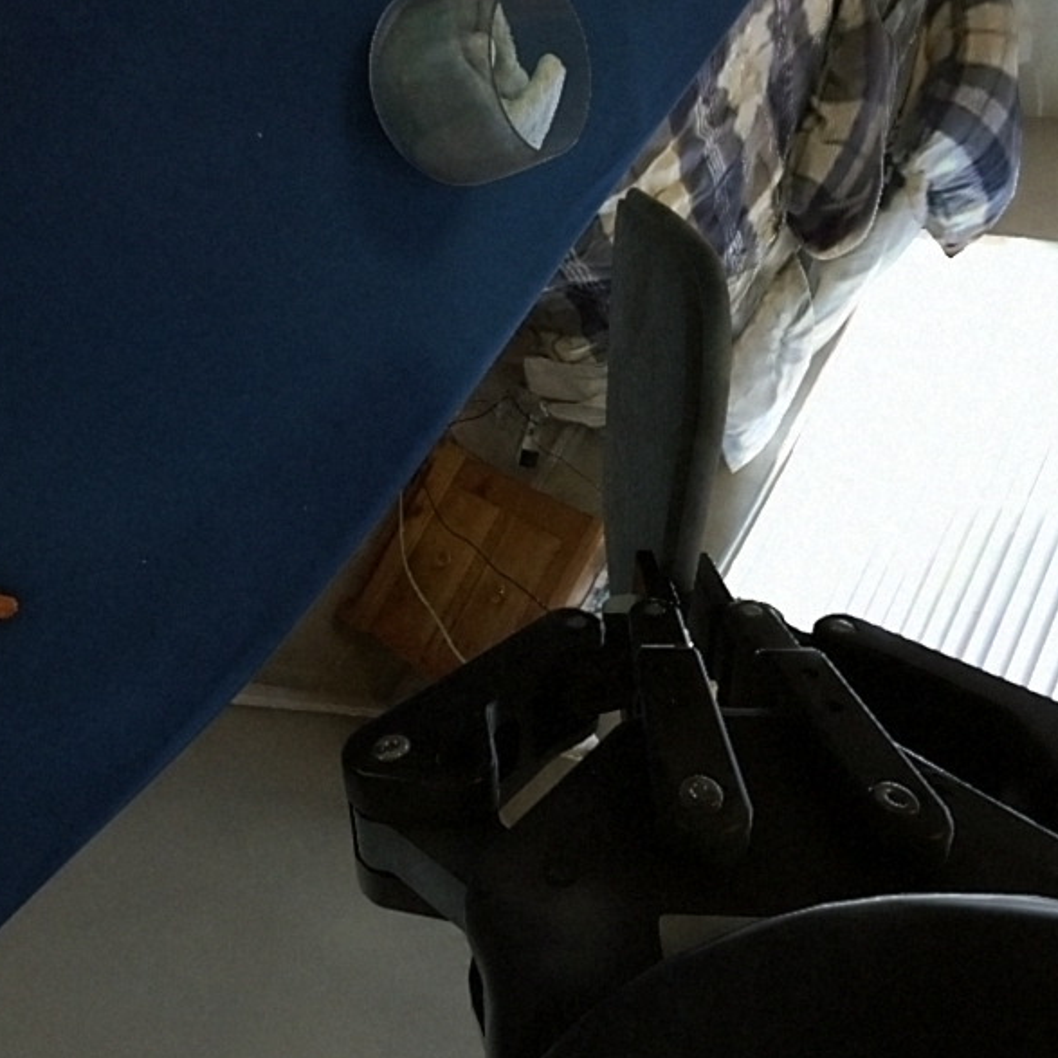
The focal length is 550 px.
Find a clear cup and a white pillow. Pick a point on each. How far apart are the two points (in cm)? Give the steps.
Clear cup: at (415, 91), depth ≈ 26.7 cm
White pillow: at (784, 327), depth ≈ 123.9 cm
Difference in the image plane ≈ 58.0 cm
Depth difference = 123.9 - 26.7 = 97.2 cm
Straight-line distance = sqrt(difference in the image plane^2 + depth difference^2) = sqrt(58.0^2 + 97.2^2) = 113.2 cm
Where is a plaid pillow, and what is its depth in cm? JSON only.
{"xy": [972, 54], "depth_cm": 130.8}
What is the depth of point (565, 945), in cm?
5.7
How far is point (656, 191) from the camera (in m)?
0.869
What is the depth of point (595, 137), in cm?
44.6
